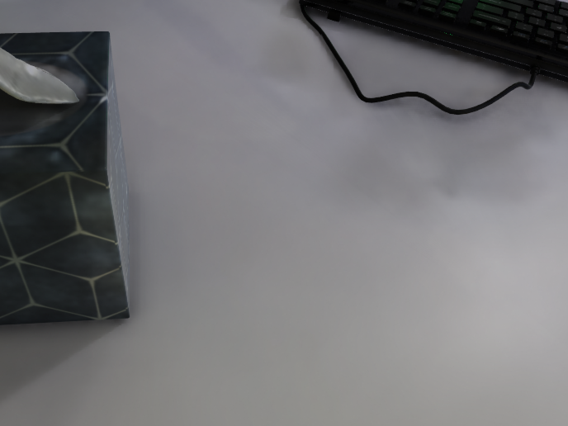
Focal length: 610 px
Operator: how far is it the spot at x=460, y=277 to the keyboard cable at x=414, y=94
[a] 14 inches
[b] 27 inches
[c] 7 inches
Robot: c
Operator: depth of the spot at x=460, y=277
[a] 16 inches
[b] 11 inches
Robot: a
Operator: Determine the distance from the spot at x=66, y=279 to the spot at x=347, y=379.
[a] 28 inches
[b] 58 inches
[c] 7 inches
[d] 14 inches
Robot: c
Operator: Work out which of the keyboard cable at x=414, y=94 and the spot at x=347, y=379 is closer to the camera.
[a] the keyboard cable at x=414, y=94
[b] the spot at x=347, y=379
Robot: b
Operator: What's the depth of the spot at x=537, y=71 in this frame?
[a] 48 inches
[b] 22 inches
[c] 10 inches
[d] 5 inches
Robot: b
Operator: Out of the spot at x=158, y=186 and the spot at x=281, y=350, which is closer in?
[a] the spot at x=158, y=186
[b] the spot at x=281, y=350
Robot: b
